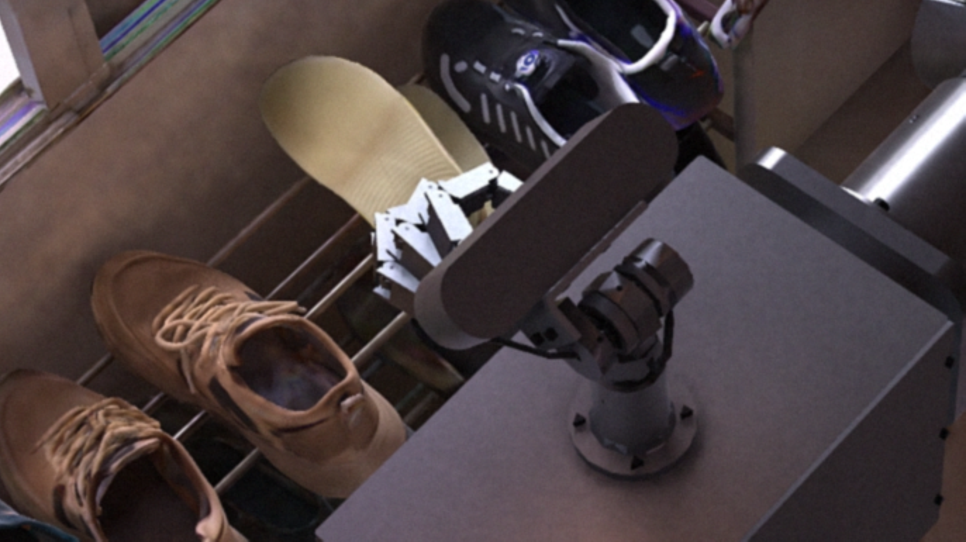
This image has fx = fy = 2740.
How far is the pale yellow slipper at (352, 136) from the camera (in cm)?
217.4
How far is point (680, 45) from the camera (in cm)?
222.0
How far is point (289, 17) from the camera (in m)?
2.253
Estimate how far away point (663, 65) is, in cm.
218.5
